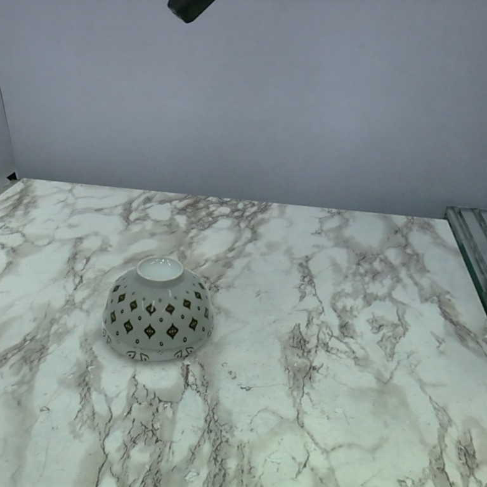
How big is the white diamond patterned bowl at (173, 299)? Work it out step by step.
Actual size ≈ 10.5 cm
Edges: (116, 338), (200, 278)
Size in the image = √((200 − 116)² + (338 − 278)²) = 103 px
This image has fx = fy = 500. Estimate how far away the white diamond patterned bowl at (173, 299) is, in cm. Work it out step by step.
Distance = focal length × actual size ÷ size in the image = 500 × 10.5 ÷ 103 = 51.0 cm
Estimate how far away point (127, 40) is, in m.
0.768
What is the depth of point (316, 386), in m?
0.464
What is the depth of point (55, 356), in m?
0.491
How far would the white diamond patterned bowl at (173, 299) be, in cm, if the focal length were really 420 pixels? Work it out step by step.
Distance = focal length × actual size ÷ size in the image = 420 × 10.5 ÷ 103 = 42.8 cm
